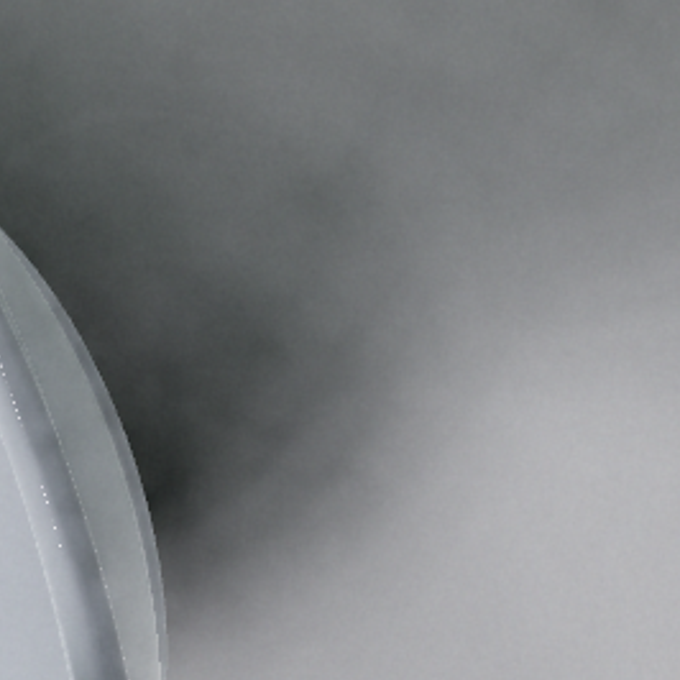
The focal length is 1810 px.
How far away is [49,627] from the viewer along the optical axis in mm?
164

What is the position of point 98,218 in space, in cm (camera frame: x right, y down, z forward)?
(-2.5, -1.2, 18.4)

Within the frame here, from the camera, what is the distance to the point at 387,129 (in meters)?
0.159

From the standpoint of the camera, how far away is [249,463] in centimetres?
18.2

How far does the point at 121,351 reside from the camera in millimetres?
188

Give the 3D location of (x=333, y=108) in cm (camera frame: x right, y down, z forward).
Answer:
(-0.1, -2.1, 16.2)

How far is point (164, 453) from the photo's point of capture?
7.42 inches

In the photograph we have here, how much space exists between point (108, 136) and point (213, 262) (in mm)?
17

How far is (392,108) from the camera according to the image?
0.159m

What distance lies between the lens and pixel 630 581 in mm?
160

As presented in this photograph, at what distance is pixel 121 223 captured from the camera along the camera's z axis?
182 mm

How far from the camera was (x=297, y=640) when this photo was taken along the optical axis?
0.186m

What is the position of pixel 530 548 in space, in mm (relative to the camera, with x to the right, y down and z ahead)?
(17, 19, 165)
